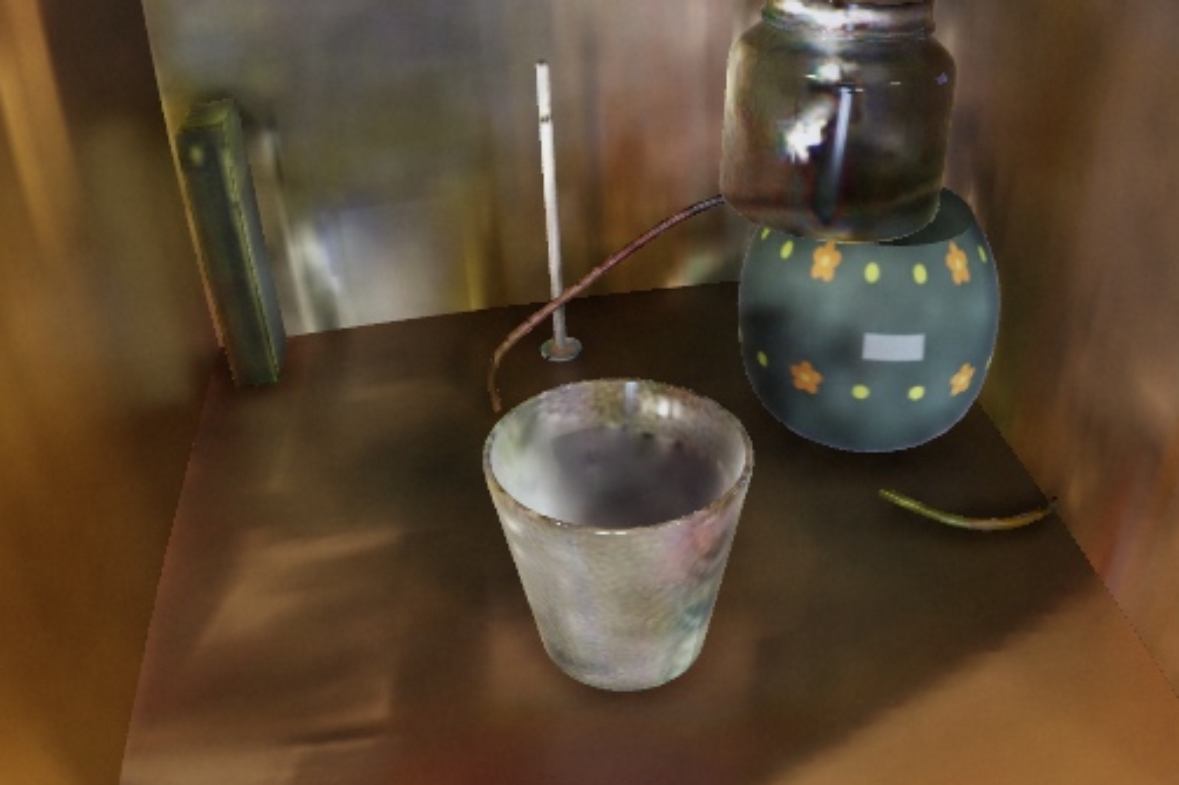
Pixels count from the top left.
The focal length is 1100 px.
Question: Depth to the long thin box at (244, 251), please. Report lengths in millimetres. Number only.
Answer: 436

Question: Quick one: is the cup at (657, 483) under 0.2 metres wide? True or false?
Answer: True

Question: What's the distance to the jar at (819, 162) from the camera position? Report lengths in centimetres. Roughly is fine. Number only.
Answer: 35

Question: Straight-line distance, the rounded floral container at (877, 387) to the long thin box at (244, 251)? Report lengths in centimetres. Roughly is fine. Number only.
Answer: 27

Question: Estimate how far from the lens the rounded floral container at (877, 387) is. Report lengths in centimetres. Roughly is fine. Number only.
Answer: 39

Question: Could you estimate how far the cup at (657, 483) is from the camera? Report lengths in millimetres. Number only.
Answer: 347

